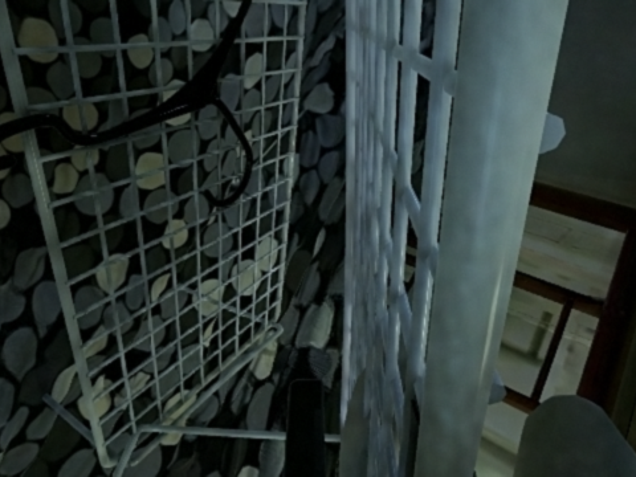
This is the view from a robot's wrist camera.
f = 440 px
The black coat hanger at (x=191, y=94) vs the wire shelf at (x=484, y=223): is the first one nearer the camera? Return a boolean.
False

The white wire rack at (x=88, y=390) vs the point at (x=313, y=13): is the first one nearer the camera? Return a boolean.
True

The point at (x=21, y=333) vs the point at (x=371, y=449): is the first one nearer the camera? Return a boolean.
False

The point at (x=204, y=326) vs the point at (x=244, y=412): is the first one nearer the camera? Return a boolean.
True

